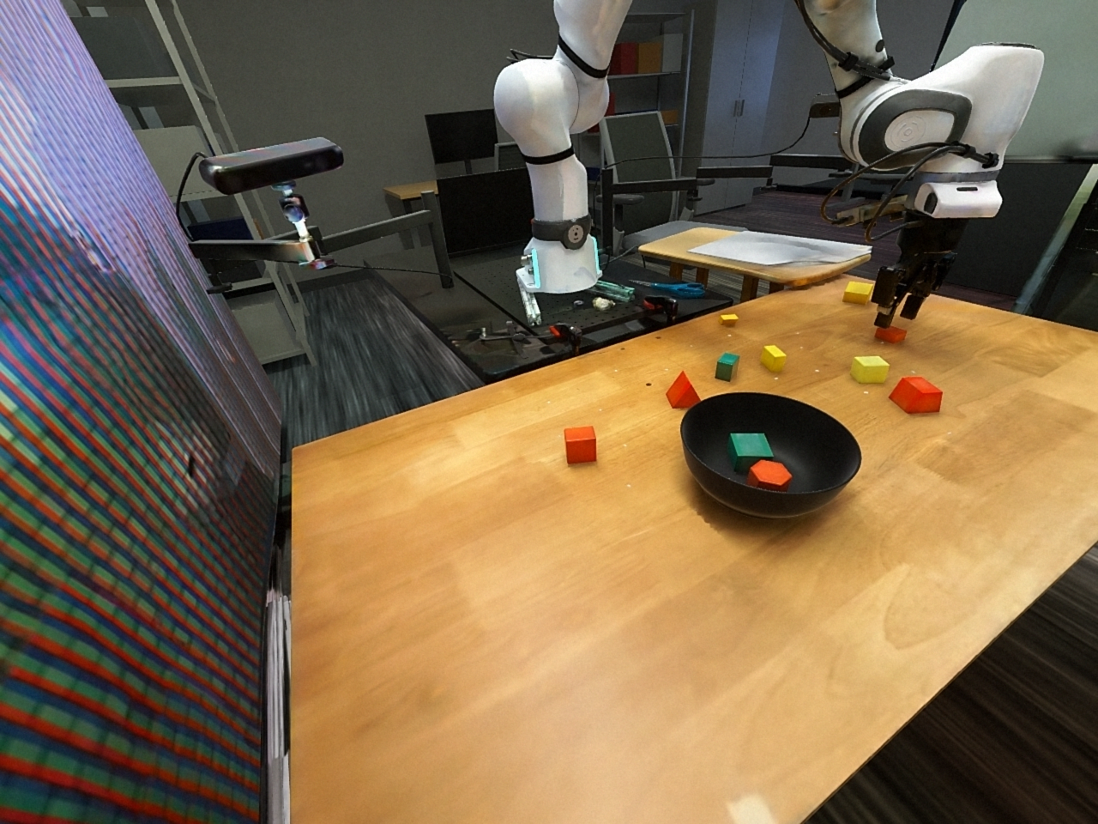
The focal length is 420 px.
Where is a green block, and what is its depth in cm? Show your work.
Pixel: (750, 448)
Opposite edges: (728, 452), (771, 452)
Apparent size = 771 - 728 = 43 px
True size ≈ 4.7 cm
Depth = focal length · true size / apparent size = 420 · 4.7 / 43 = 45.9 cm
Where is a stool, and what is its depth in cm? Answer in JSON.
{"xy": [672, 250], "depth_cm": 119.3}
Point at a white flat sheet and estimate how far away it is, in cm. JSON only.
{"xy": [733, 245], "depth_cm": 116.2}
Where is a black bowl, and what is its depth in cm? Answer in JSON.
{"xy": [791, 430], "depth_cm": 50.2}
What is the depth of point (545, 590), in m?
0.393
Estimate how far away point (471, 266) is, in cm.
127.0
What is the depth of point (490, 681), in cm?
33.3
